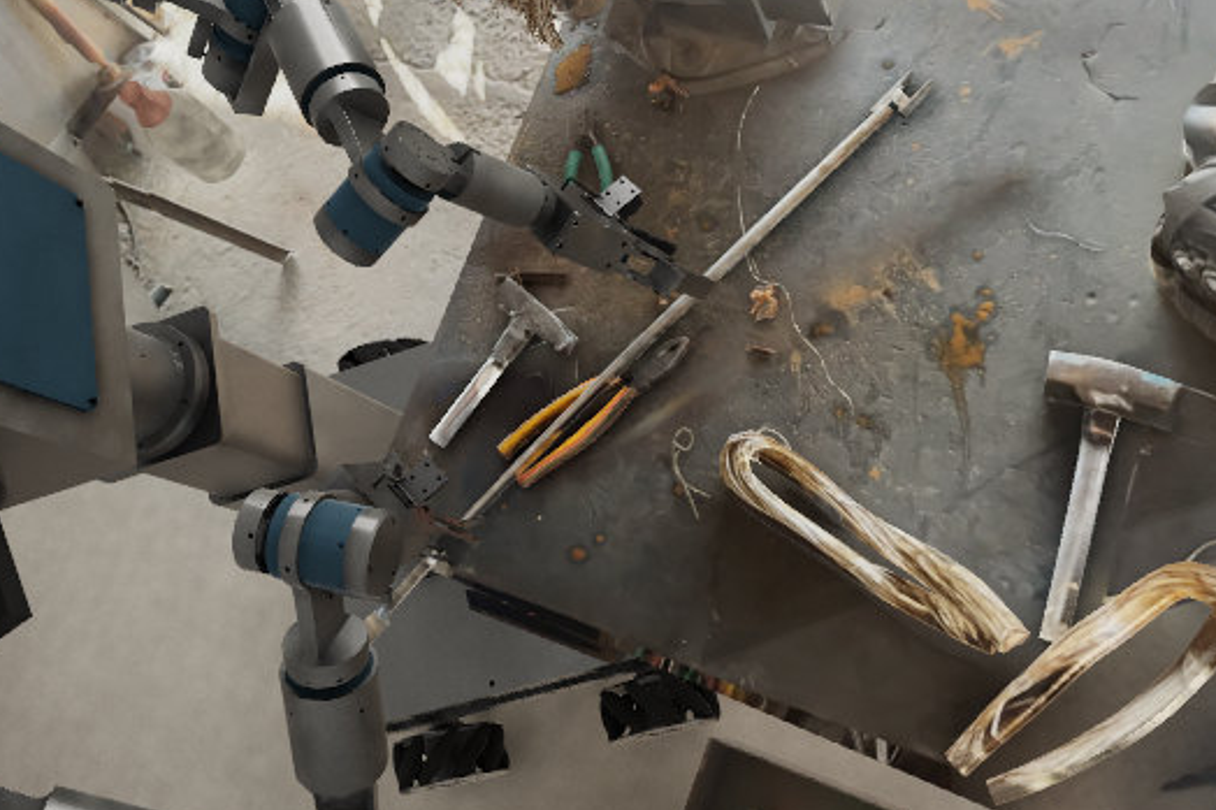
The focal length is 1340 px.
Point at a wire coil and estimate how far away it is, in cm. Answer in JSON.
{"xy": [961, 609], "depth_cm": 112.0}
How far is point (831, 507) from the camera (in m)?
1.192
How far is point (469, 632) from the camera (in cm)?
195.8
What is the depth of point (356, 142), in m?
1.022
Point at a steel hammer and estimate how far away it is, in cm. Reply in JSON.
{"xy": [1149, 407], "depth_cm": 113.1}
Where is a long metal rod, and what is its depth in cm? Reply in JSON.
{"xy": [757, 235], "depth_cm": 131.9}
